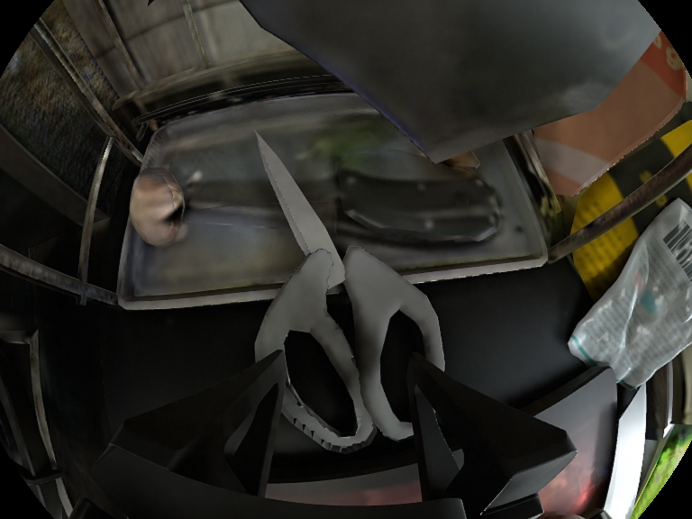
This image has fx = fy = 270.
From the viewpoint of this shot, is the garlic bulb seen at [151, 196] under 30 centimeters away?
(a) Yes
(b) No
(a) Yes
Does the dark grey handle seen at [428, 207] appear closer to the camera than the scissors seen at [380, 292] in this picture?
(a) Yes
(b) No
(b) No
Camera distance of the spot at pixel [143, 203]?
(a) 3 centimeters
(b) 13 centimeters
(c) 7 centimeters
(b) 13 centimeters
